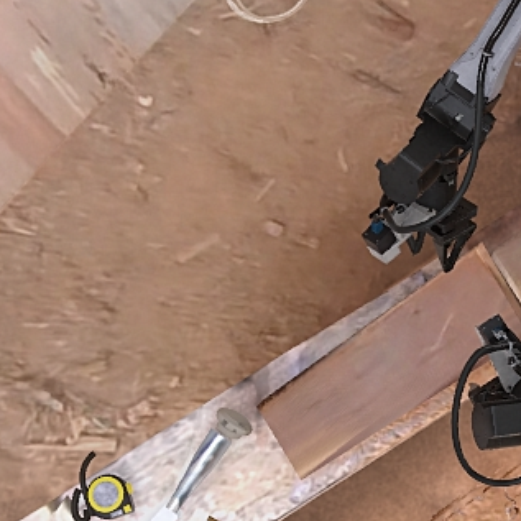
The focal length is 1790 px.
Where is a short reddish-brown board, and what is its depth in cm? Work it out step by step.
Position in the image: (332, 405)
Edge pixels: (274, 435), (507, 287)
Span in the image = sqrt((507 - 274)^2 + (435 - 287)^2) = 276 px
Real span ≈ 37.0 cm
Depth = focal length * real span / span in the image = 1790 * 37.0 / 276 = 240.0 cm
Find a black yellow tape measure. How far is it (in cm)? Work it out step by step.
Position in the image: (107, 502)
Edge pixels: (74, 491), (124, 480)
Span in the image = sqrt((124 - 74)^2 + (491 - 480)^2) = 51 px
Real span ≈ 6.7 cm
Depth = focal length * real span / span in the image = 1790 * 6.7 / 51 = 235.2 cm
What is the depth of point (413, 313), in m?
2.419
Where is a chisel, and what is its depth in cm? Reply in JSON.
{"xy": [199, 465], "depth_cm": 235.8}
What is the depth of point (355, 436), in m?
2.381
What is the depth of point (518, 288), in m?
2.438
